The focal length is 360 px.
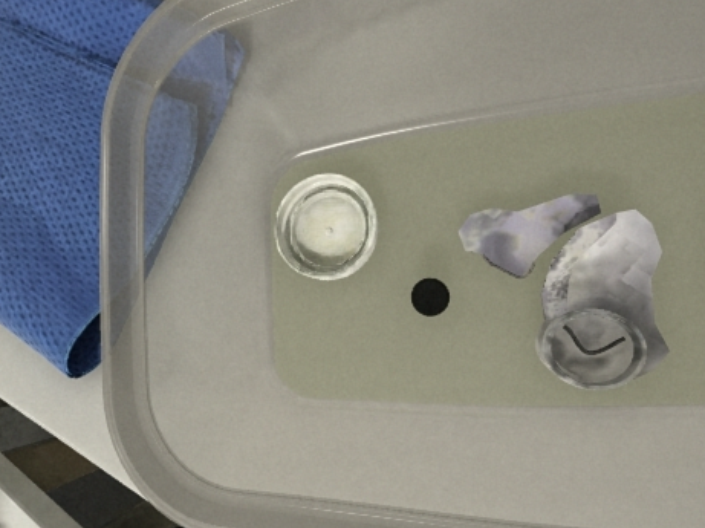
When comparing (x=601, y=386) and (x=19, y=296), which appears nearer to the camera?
(x=601, y=386)

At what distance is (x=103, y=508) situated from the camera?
36.7 cm

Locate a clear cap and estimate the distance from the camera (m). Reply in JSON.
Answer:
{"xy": [328, 222], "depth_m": 0.117}

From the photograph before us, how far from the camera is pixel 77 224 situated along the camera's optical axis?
13.1 cm

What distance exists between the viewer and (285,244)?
0.114 m

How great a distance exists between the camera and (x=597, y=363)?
0.294 ft

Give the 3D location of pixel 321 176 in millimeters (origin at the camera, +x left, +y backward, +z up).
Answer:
(11, -112, 24)

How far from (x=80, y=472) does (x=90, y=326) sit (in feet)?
2.086

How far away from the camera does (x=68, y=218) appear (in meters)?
0.132

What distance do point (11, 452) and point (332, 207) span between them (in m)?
0.747

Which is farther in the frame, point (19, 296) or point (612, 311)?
point (19, 296)

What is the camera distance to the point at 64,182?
135 mm

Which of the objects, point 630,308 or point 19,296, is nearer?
point 630,308

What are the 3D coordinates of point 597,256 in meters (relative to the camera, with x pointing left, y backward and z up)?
(-0.058, -0.093, -0.001)

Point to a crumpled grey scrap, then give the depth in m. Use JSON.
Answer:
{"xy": [581, 288], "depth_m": 0.094}

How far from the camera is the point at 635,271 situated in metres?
0.092

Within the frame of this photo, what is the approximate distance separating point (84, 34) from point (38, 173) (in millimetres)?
58

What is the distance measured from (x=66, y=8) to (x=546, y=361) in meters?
0.214

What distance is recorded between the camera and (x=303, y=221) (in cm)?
11.9
